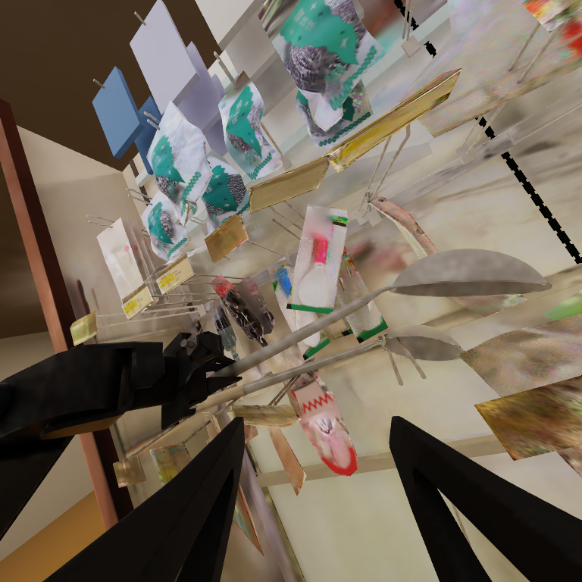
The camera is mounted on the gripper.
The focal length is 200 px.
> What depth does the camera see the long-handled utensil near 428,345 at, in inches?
15.6
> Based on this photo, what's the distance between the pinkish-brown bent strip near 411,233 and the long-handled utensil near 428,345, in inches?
8.7
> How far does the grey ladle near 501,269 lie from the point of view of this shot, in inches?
6.2
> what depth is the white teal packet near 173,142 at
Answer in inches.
12.8
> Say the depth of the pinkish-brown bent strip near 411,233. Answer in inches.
14.8
